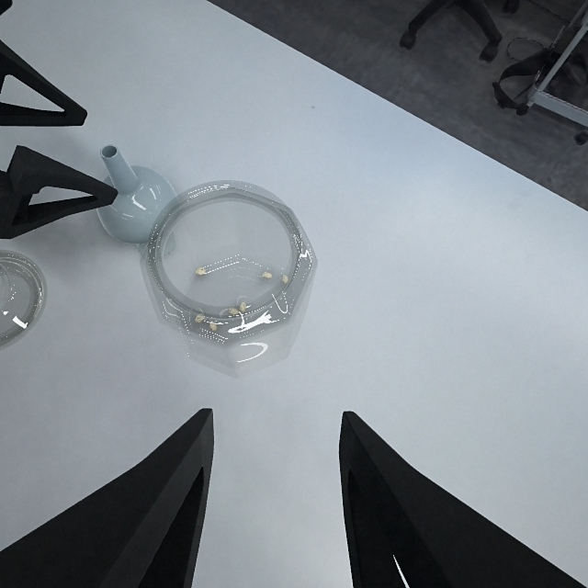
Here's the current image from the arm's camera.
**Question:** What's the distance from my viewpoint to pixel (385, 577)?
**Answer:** 8.6 cm

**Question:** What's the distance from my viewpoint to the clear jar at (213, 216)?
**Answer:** 32.5 cm

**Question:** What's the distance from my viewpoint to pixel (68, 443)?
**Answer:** 34.0 cm

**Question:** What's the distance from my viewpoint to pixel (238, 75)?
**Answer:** 49.3 cm

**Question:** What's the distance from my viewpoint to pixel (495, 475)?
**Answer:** 34.7 cm

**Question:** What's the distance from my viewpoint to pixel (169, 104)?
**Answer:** 47.2 cm

